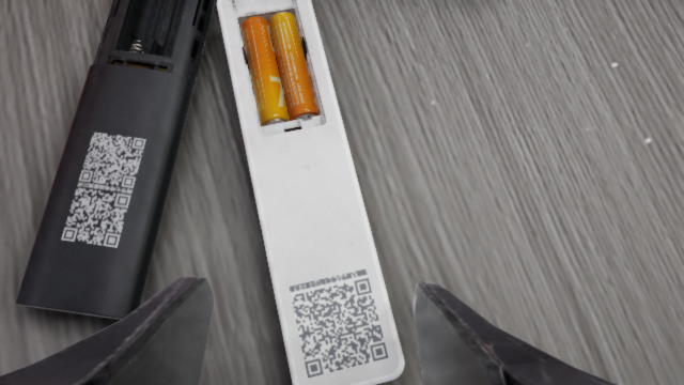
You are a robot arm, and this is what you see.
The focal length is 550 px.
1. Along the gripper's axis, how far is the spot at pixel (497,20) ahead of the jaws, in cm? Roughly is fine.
About 13 cm.
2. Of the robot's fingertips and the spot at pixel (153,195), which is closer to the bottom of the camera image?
The robot's fingertips are closer to the bottom edge than the spot at pixel (153,195).
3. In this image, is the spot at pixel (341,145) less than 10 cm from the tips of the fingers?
Yes.
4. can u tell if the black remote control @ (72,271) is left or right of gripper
Left, as far as I can tell.
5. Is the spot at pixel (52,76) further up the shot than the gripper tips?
Yes.
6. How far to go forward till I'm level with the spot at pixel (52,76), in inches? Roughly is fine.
4 in.
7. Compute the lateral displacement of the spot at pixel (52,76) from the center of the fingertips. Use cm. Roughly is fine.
11 cm left or so.
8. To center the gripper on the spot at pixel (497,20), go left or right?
Right, no doubt.
